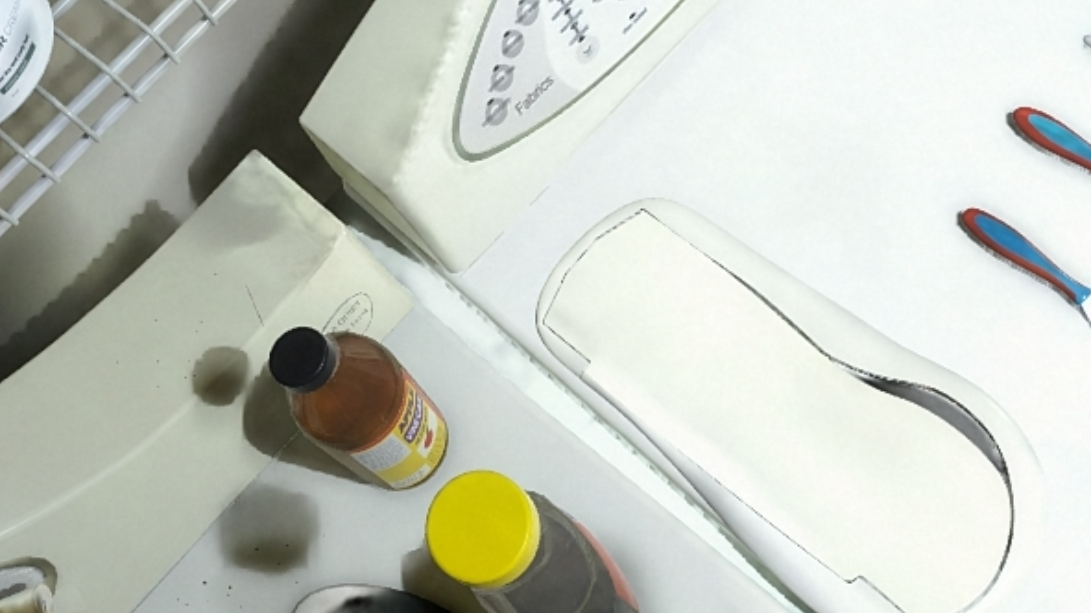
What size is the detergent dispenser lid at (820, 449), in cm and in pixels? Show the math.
Actual span ≈ 30.4 cm
Edge pixels: (568, 273), (996, 572)
Apparent span = sqrt((996 - 568)^2 + (572 - 273)^2) = 522 px
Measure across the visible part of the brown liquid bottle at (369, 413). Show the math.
Actual span ≈ 6.3 cm
Edge pixels: (337, 460), (402, 367)
Apparent span = sqrt((402 - 337)^2 + (460 - 367)^2) = 113 px
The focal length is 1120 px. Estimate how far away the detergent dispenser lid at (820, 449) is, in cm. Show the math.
Depth = focal length * actual span / apparent span = 1120 * 30.4 / 522 = 65.2 cm
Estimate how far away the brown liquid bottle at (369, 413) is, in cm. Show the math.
Depth = focal length * actual span / apparent span = 1120 * 6.3 / 113 = 62.4 cm
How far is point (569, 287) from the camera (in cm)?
73.7
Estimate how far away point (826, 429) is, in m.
0.667
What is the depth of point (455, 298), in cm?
77.0
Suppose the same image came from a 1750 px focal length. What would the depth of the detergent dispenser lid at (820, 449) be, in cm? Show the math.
Depth = focal length * actual span / apparent span = 1750 * 30.4 / 522 = 101.9 cm
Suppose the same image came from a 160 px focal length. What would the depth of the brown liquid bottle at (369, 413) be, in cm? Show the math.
Depth = focal length * actual span / apparent span = 160 * 6.3 / 113 = 8.9 cm
